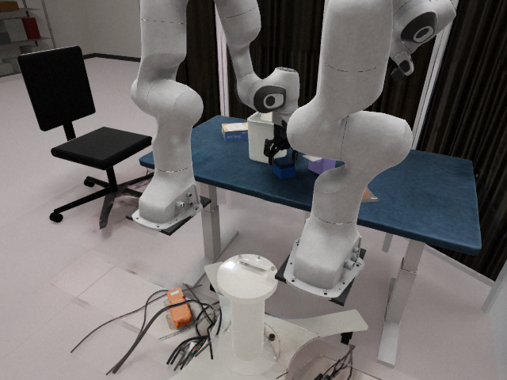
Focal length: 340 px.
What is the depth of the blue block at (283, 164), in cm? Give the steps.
True size: about 8.1 cm
Endpoints: (282, 156), (285, 178)
Size in the image = sqrt((285 - 282)^2 + (178 - 156)^2) = 22 px
Depth = focal length * true size / size in the image = 340 * 8.1 / 22 = 125.2 cm
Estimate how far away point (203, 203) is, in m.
1.10
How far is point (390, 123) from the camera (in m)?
0.66
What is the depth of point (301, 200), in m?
1.13
